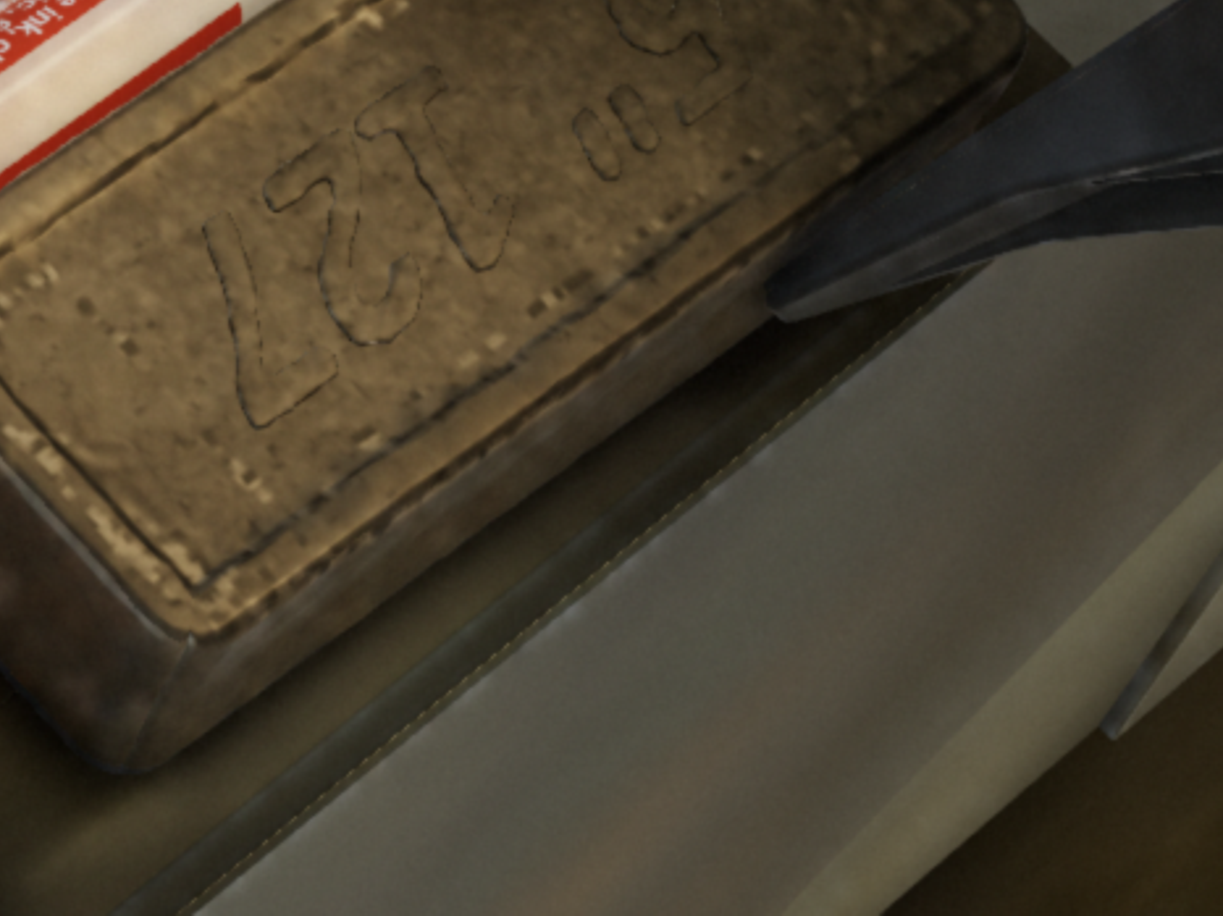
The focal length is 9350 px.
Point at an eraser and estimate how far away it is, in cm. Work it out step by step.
Location: (649, 103)
Endpoints: (254, 13), (579, 459)
Apparent span = sqrt((579 - 254)**2 + (459 - 13)**2) = 552 px
Real span ~ 5.6 cm
Distance from the camera = focal length * real span / apparent span = 9350 * 5.6 / 552 = 94.9 cm
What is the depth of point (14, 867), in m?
0.908
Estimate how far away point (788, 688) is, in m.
1.661
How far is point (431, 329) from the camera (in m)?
0.919
